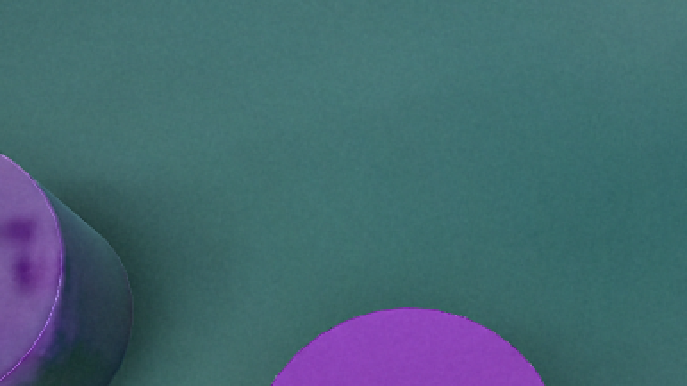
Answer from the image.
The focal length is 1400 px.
From the viewpoint of this photo, the surface at x=57, y=331 is fourteen centimetres away.
From the viewpoint of this photo, the surface at x=496, y=381 is twelve centimetres away.
The camera's distance to the surface at x=18, y=318 comes out to fourteen centimetres.
Straight-line distance, the surface at x=20, y=240 to the surface at x=31, y=349: one centimetre.
The estimated distance from the surface at x=57, y=331 to the surface at x=40, y=234 is one centimetre.
